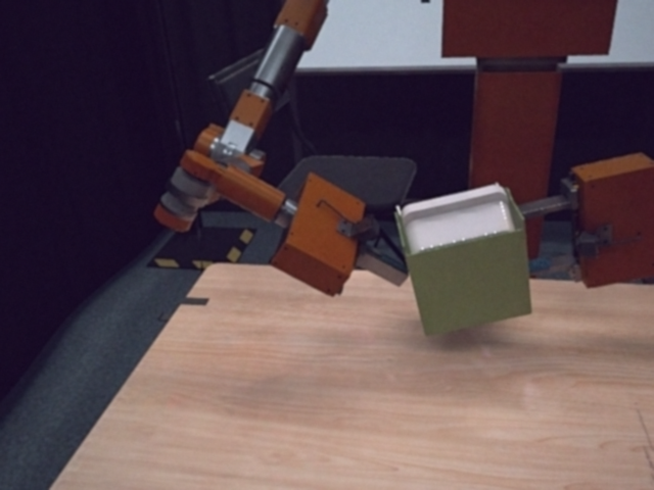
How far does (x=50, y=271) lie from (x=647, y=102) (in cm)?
217.7

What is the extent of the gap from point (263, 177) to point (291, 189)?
2.894 feet

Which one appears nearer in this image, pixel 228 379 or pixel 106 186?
pixel 228 379

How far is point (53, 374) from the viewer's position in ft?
5.91

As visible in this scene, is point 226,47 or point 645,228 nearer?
point 645,228

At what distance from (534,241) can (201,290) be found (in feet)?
2.10

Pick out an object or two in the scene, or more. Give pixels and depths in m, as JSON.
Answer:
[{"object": "green box", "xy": [473, 287], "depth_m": 0.744}]

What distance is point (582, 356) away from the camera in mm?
803

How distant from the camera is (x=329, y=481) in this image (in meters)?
0.65

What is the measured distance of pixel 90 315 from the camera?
6.784 feet

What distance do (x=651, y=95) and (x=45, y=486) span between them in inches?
89.74

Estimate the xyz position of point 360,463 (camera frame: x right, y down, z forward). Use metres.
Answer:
(0.037, 0.243, 0.666)

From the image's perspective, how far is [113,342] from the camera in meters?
1.93

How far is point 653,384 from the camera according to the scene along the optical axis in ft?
2.46

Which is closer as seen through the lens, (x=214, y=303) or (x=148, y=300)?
(x=214, y=303)

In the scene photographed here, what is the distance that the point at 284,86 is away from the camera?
3.503 feet

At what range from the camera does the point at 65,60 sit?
6.542 feet

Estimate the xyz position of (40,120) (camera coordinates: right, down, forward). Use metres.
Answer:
(-0.901, -0.390, 1.890)
